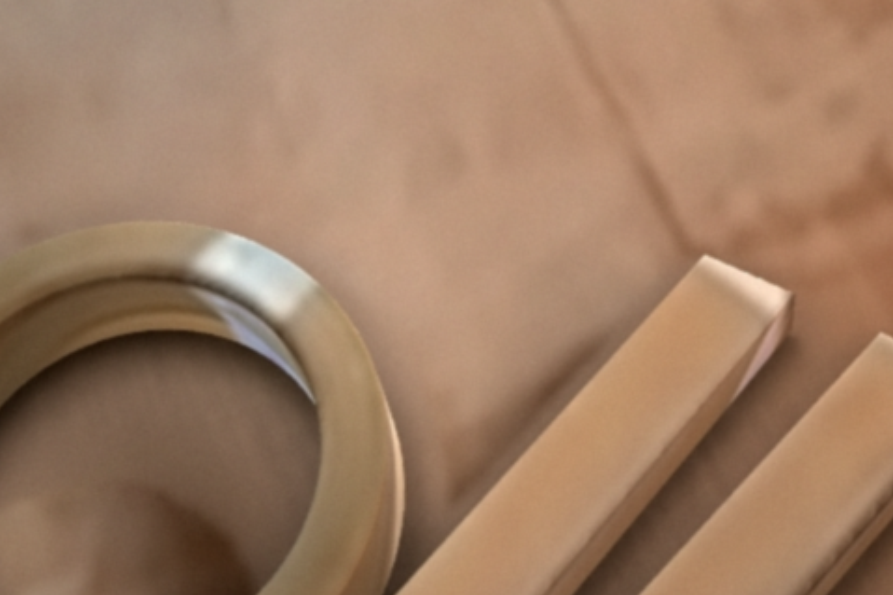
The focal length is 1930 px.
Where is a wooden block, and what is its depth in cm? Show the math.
Location: (511, 539)
Endpoints: (535, 441), (628, 526)
Size in the image = √((628 − 535)² + (526 − 441)²) = 126 px
Real size ≈ 2.4 cm
Depth = focal length × real size / size in the image = 1930 × 2.4 / 126 = 36.8 cm
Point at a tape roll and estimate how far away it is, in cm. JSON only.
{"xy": [27, 336], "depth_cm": 38.1}
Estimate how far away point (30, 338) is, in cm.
38.2
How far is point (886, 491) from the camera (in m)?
0.343
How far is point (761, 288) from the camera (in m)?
0.366
